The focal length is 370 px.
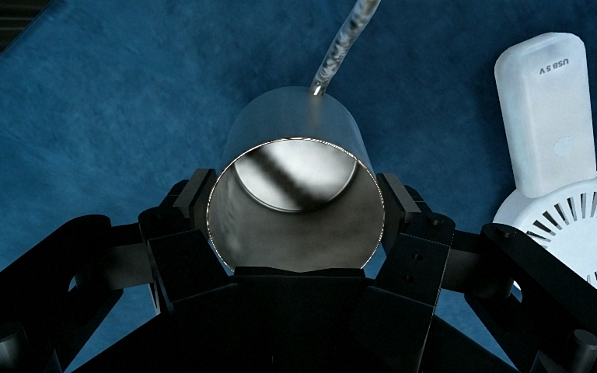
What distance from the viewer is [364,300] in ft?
0.217

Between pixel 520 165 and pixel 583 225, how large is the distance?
54 millimetres

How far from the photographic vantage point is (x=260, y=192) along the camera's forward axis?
20.7cm

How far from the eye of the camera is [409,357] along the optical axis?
0.055 meters

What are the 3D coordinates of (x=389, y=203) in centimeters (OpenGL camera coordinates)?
(3.2, -0.6, -13.1)

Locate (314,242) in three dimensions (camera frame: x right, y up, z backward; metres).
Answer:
(0.008, -0.027, -0.178)

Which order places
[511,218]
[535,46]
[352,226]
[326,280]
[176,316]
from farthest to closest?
[511,218]
[535,46]
[352,226]
[326,280]
[176,316]

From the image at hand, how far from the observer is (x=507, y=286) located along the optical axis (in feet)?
0.346

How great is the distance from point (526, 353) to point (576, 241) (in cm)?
18.7

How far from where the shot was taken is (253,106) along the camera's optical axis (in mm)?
173

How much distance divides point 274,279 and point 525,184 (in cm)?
21.0

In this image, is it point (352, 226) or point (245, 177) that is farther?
point (245, 177)

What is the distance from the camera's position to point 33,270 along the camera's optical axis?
83 mm

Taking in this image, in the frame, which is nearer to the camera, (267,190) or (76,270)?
(76,270)

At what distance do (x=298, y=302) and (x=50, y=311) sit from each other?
54 millimetres

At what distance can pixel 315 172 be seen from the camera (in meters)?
0.203

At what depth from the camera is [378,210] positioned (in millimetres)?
139

